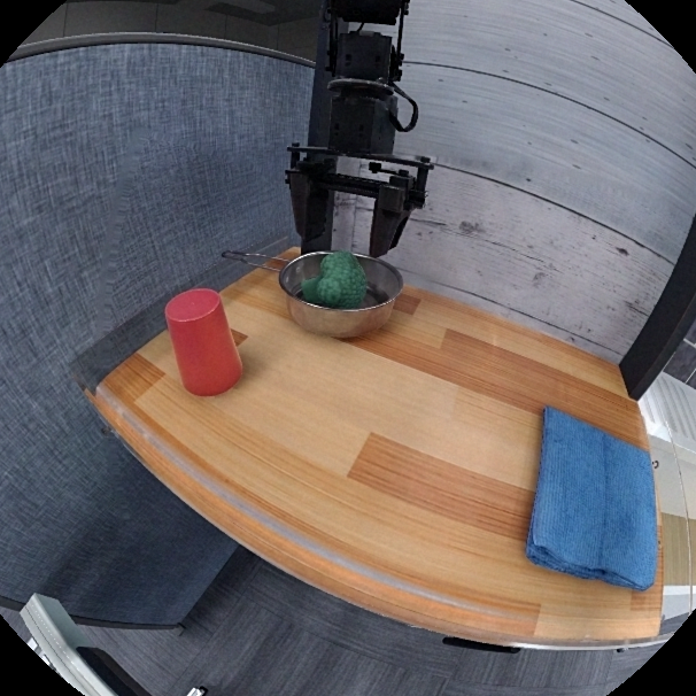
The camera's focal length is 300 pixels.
[request] How much distance separates the camera from the silver metal pan located at (342, 322) (inches)?
[reply] 8.1 inches
[request] Is it more than 20 inches from the camera to the green toy broccoli located at (329, 290)?
[reply] no
[request] Work out how far the red cup located at (215, 350) is from the camera's viewpoint. Report lengths in inches.
[reply] 6.1 inches
[request] How far off is the spot at (261, 337) from whoever took this picture (inches)?
[reply] 8.4 inches
[request] Which is further off, the spot at (298, 670) or the spot at (321, 434)?
[reply] the spot at (298, 670)
[request] Estimate depth: the blue napkin located at (588, 482). Report lengths in inches.
[reply] 4.9 inches
[request] If I'm looking through this camera, how far away is the spot at (187, 445) (inches)?
[reply] 5.6 inches
